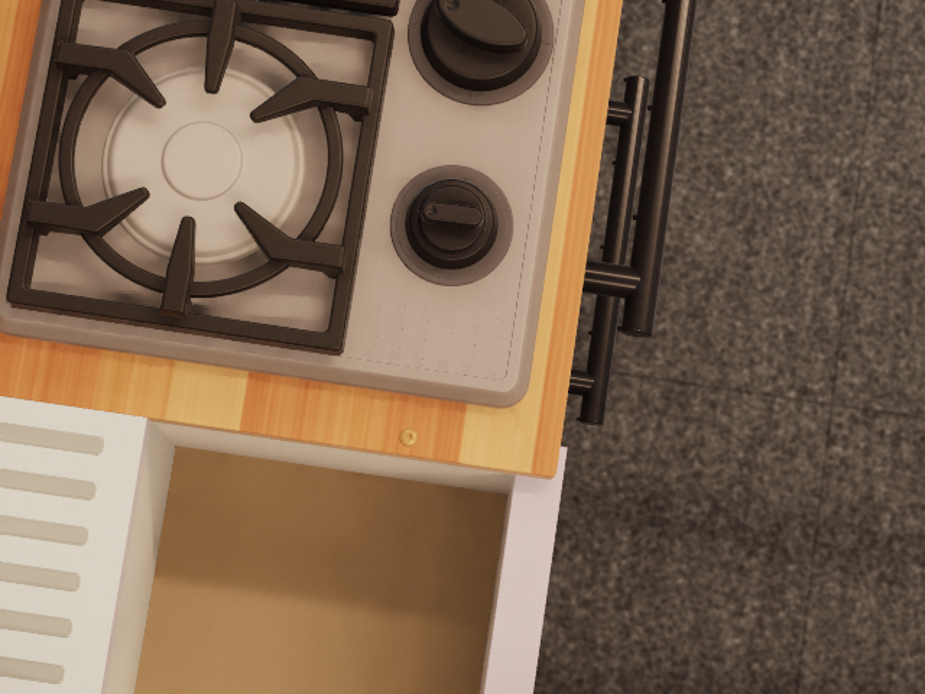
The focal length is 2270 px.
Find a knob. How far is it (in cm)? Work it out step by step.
Pixel: (448, 229)
Edge pixels: (419, 191), (484, 256)
Apparent span = √((484 − 419)² + (256 − 191)²) = 92 px
Physical span ≈ 3.6 cm
Depth = focal length × physical span / apparent span = 2270 × 3.6 / 92 = 88.8 cm
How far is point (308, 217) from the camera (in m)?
0.893
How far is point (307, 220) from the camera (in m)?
0.892
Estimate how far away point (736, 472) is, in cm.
141.8
